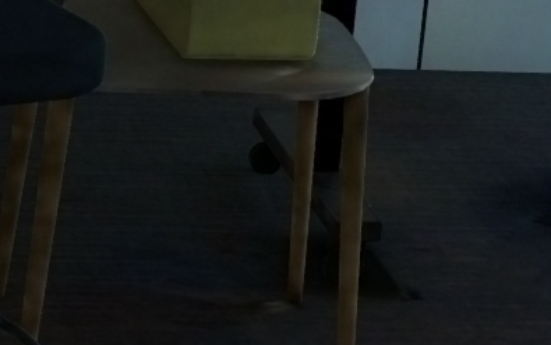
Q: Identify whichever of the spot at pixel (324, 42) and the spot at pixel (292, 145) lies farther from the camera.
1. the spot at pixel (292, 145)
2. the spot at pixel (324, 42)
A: 1
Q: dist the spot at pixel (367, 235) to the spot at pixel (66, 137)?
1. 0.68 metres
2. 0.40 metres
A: 1
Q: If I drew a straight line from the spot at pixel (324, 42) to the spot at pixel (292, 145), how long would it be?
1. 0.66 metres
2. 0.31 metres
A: 1
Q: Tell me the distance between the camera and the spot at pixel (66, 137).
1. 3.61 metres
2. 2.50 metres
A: 1
